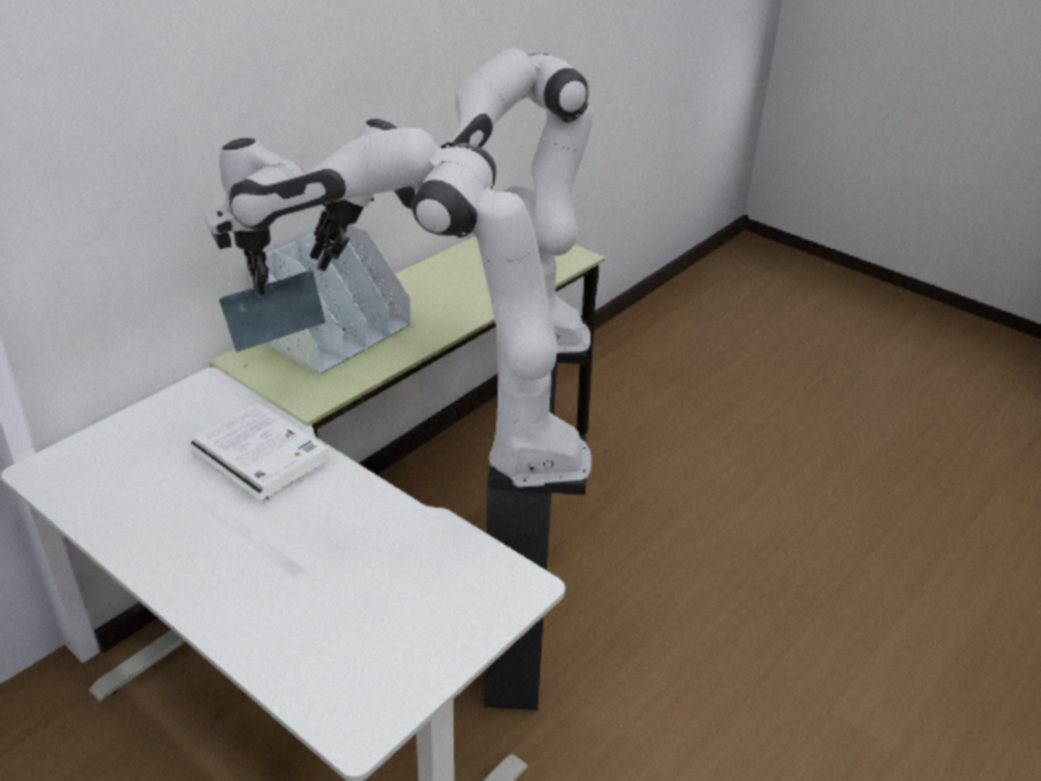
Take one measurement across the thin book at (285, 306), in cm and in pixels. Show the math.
Physical size ≈ 20.8 cm
Endpoints: (227, 325), (318, 296)
Size in pixels = √((318 - 227)² + (325 - 296)²) = 96 px
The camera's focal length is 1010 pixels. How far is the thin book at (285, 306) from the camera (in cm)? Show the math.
Depth = focal length · physical size / size in pixels = 1010 · 20.8 / 96 = 218.8 cm
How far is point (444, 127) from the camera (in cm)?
297.7
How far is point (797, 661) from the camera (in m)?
2.79
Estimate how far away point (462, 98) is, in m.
2.17
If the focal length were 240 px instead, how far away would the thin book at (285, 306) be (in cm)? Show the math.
Depth = focal length · physical size / size in pixels = 240 · 20.8 / 96 = 52.0 cm
